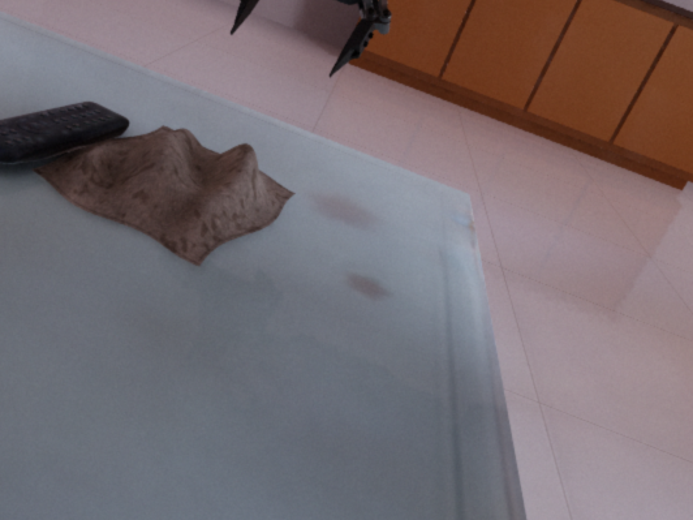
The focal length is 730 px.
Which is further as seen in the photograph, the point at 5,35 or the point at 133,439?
the point at 5,35

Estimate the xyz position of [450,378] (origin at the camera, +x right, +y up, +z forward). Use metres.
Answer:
(0.062, -0.072, 0.463)

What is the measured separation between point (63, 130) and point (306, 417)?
0.297 m

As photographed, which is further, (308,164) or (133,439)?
(308,164)

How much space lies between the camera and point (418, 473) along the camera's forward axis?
0.372 meters

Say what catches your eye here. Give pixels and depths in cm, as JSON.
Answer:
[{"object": "grey brown cloth", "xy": [171, 171], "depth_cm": 50.7}, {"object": "black remote control", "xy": [85, 116], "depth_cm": 56.0}]

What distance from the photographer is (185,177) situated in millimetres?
523

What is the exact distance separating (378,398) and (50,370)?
7.00 inches

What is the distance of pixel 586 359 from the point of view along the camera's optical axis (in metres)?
1.652

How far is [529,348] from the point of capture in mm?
1590

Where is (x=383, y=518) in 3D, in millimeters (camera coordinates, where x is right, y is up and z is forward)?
(15, -114, 336)

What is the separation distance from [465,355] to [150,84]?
46.1cm

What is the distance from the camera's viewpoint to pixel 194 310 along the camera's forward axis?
41.8 cm

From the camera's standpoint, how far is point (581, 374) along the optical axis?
1.576 meters

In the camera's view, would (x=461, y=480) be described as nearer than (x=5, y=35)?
Yes

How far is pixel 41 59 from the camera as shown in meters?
0.697

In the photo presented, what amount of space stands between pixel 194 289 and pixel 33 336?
11.2cm

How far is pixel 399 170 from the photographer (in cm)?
81.0
